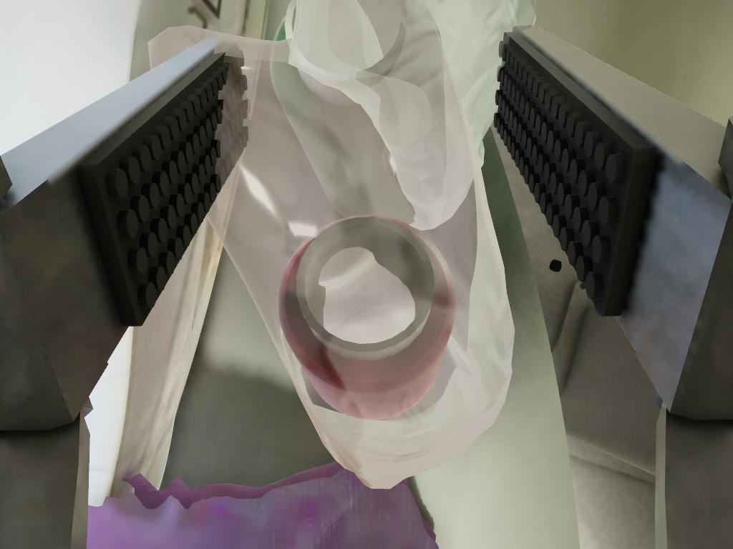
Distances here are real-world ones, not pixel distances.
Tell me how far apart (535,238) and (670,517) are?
61.6 cm

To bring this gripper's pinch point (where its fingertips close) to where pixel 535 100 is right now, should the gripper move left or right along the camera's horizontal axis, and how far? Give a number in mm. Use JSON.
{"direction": "right", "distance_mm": 26}

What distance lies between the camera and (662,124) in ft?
0.206

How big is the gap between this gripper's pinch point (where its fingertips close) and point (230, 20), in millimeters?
111

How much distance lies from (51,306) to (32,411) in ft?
0.034

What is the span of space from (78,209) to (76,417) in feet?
0.069

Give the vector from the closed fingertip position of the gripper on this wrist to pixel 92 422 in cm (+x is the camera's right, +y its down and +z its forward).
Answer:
(-7.2, 7.9, 2.7)

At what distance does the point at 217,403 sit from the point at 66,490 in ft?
0.604

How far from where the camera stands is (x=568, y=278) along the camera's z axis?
63.5 centimetres

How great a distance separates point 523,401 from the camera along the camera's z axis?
22.9 cm

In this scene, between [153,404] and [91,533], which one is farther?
[153,404]

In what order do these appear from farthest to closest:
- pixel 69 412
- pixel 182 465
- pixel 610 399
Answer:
pixel 610 399 → pixel 182 465 → pixel 69 412

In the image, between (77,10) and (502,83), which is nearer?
(502,83)

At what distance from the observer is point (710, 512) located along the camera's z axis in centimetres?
4.9

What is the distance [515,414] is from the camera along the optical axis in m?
0.228

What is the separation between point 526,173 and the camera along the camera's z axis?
0.100 meters

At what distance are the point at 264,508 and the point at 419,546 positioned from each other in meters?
0.067

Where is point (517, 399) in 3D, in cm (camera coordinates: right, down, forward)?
(5.8, 4.8, 22.9)

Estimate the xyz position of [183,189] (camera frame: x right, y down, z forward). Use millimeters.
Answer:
(-26, -12, 85)

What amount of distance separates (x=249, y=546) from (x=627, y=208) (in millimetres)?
135

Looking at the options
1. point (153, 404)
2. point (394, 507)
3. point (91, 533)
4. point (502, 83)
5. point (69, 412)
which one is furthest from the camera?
point (394, 507)

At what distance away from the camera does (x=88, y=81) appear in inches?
6.27

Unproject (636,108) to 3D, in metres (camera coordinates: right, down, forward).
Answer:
(0.031, -0.019, 0.068)

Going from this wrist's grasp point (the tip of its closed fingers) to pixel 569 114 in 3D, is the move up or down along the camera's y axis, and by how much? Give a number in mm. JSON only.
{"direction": "down", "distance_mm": 20}

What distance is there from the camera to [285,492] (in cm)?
16.8

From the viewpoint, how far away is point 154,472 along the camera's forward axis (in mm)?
185
